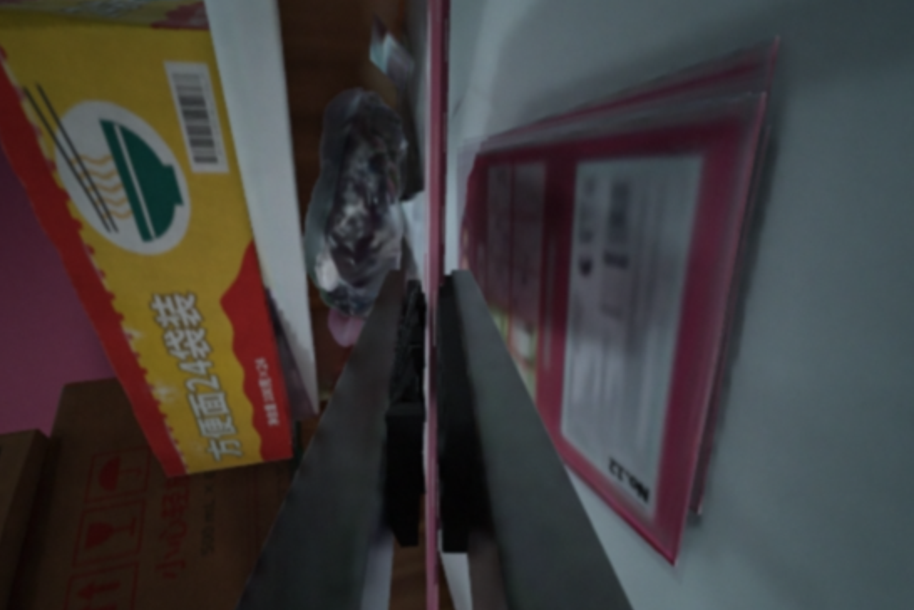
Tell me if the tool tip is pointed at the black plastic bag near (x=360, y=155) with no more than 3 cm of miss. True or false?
False.

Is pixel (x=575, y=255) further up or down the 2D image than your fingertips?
Up.

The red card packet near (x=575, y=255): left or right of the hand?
right

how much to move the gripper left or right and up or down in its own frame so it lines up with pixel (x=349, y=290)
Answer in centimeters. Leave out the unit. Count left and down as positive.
[8.0, 11.7]

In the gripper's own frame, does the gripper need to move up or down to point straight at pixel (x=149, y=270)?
down

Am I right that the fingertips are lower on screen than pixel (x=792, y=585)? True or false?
False.

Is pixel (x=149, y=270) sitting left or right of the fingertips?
left

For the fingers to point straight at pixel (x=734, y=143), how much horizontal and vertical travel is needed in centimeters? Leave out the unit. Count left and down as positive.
[-7.3, -3.2]

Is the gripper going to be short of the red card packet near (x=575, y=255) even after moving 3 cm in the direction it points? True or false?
True.

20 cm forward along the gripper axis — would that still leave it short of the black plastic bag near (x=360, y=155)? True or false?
True.

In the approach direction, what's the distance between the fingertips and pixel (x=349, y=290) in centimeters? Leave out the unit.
33.3

